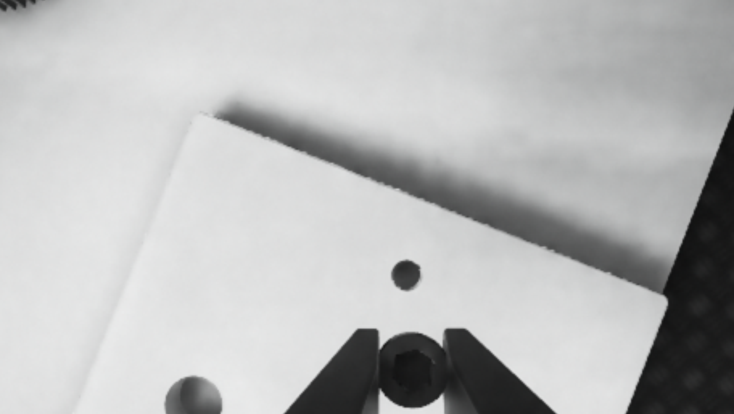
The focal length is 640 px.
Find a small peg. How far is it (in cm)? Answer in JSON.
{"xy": [424, 376], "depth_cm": 11.5}
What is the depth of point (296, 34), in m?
0.203
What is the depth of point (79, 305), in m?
0.202
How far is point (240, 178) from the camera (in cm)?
18.9
